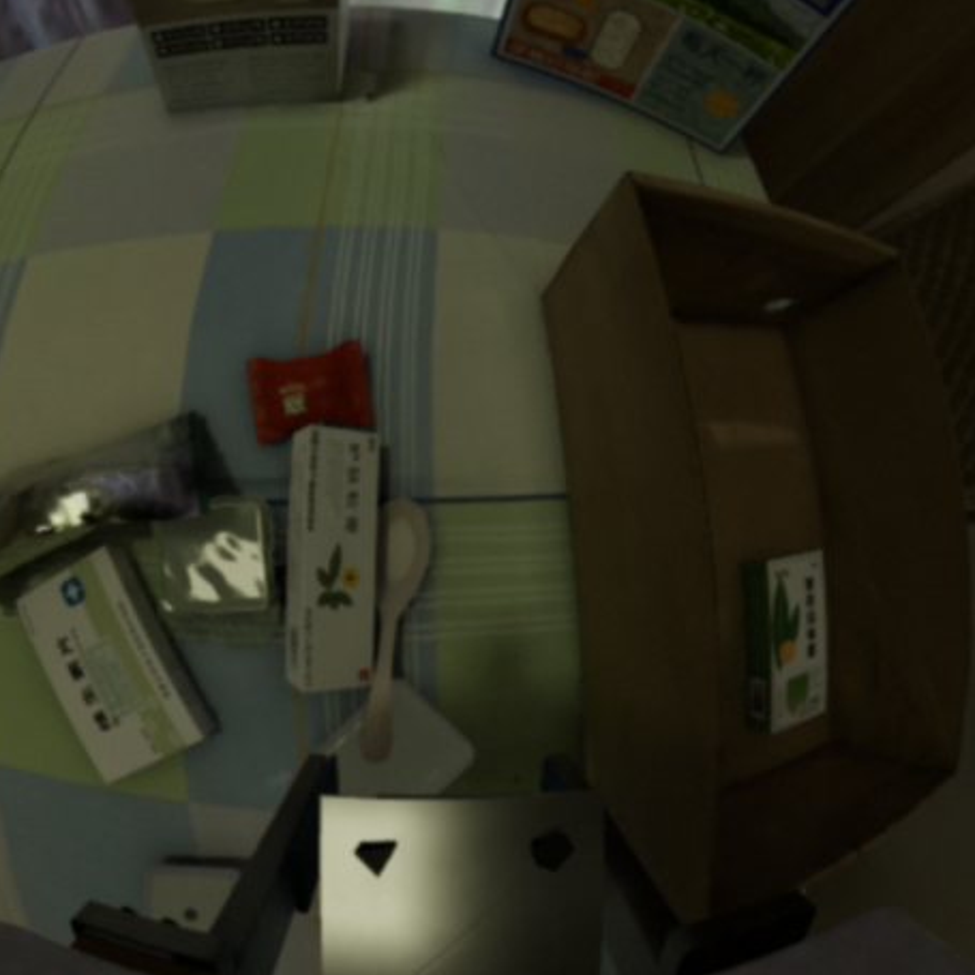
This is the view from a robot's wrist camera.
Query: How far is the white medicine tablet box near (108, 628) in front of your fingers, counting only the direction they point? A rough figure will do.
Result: 8 cm
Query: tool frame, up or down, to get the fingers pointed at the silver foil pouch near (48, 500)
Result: up
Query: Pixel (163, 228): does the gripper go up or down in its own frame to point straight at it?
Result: up
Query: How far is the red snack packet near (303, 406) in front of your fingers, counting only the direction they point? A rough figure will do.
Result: 12 cm
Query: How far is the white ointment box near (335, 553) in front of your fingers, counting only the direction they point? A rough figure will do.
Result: 9 cm
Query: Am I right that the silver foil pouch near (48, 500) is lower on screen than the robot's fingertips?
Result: no
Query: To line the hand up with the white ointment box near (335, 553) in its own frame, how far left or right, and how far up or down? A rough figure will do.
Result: left: 5 cm / up: 7 cm
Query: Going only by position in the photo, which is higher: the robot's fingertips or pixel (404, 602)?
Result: pixel (404, 602)
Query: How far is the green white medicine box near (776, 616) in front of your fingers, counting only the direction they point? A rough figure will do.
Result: 12 cm
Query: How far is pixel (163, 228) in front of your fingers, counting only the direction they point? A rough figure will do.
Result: 13 cm
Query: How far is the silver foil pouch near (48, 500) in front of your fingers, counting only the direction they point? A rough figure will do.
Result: 5 cm
